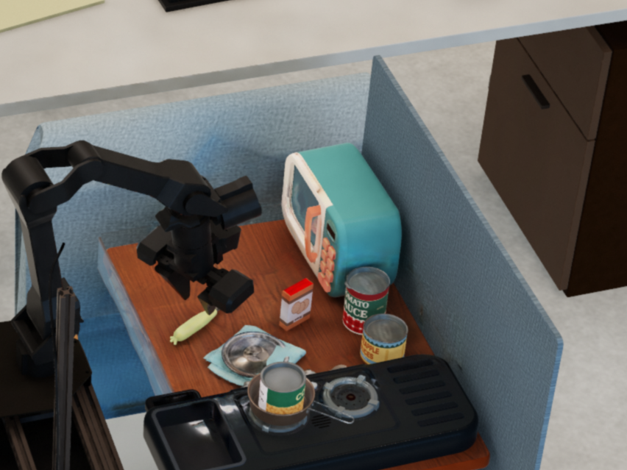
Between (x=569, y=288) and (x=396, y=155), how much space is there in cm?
121.2

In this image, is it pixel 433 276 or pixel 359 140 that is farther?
pixel 359 140

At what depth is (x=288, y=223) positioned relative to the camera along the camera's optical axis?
4270mm

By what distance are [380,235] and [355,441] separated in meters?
0.373

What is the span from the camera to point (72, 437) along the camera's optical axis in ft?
12.980

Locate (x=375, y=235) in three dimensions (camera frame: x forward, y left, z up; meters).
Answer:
(4.097, -0.094, -0.001)

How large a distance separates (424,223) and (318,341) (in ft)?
0.791

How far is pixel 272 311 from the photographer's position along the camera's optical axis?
162.89 inches

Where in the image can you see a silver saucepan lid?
(252,348)

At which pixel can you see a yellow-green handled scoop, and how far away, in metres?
(182, 333), 4.060 metres

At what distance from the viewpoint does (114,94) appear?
14.743 ft

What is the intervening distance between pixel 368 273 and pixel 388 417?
279 millimetres

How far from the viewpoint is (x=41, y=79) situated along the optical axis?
4.481m

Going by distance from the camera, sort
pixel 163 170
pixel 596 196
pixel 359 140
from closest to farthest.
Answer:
pixel 163 170, pixel 359 140, pixel 596 196

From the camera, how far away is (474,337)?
12.978 ft

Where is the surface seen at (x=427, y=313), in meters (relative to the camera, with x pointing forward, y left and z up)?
(4.118, -0.173, -0.120)

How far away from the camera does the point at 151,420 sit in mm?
3876

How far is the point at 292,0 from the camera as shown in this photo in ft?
15.457

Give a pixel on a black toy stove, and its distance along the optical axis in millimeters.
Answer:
[402, 426], 3908 millimeters

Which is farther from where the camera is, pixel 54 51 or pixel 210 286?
pixel 54 51
